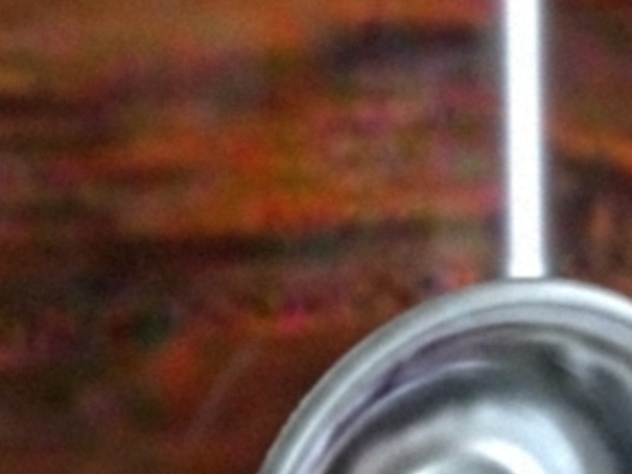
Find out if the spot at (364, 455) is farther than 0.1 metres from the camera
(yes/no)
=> Yes
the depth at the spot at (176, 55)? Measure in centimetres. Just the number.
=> 17.3
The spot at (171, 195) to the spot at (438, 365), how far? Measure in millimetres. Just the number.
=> 34
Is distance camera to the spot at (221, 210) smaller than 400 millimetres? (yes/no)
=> Yes
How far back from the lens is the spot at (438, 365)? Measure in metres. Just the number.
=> 0.174
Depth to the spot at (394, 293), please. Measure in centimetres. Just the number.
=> 18.8
